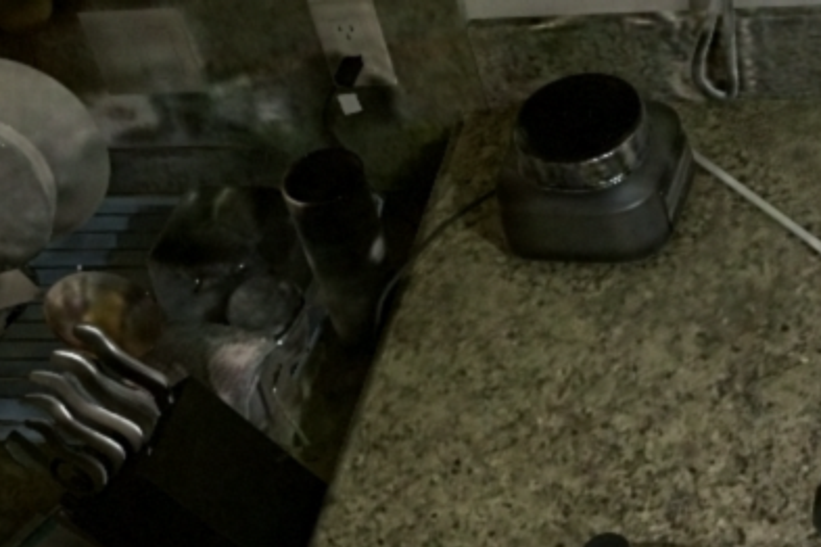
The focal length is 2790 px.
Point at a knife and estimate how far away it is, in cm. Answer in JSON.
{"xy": [147, 374], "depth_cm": 251.9}
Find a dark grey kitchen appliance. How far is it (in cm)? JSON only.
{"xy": [583, 157], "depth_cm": 261.2}
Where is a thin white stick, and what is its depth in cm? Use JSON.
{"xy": [753, 199], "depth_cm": 267.9}
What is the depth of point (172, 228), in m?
2.89
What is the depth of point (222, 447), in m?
2.55
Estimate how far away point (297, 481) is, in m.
2.60
